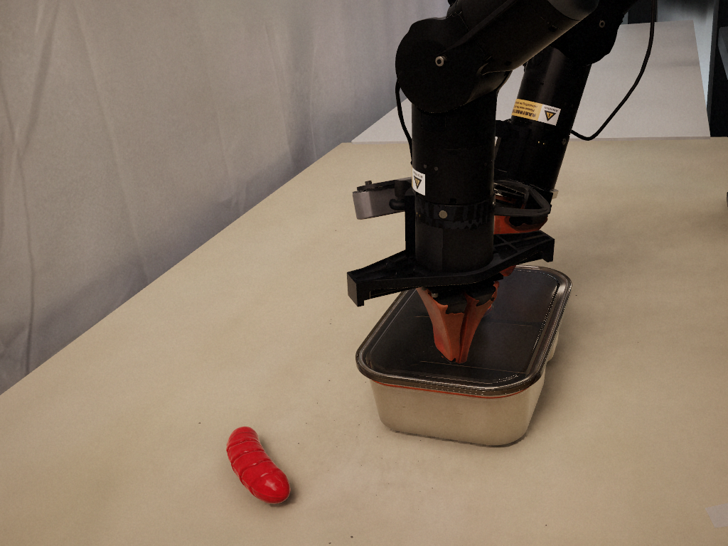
- 3D distance between the spot at [283, 210] and the red sausage at pixel [260, 464]: 675 millimeters
- the spot at [447, 23] depth value: 455 millimeters
- depth to the red sausage at pixel [260, 464]: 572 millimeters
- sensor-to-steel lunch box at pixel [460, 414] distance: 593 millimeters
- z offset the spot at [283, 210] from the spot at [372, 452]: 584 millimeters
- depth of the spot at [555, 416]: 630 millimeters
